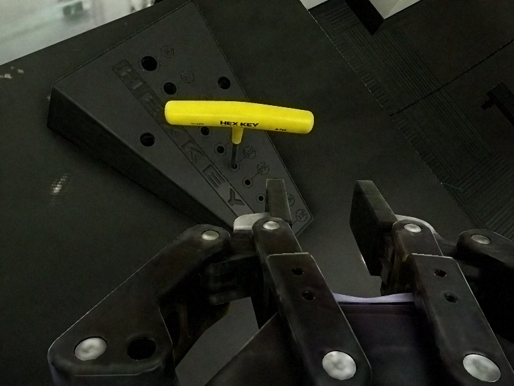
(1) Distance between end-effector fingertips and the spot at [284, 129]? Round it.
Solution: Roughly 6 cm.
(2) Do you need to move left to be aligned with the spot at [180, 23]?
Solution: Yes.
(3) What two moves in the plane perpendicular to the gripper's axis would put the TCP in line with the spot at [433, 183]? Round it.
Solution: Right: 14 cm, down: 8 cm.
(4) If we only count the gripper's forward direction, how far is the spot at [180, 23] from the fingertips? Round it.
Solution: Roughly 19 cm.
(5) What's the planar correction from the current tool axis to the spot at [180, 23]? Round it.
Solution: Left: 8 cm, up: 6 cm.
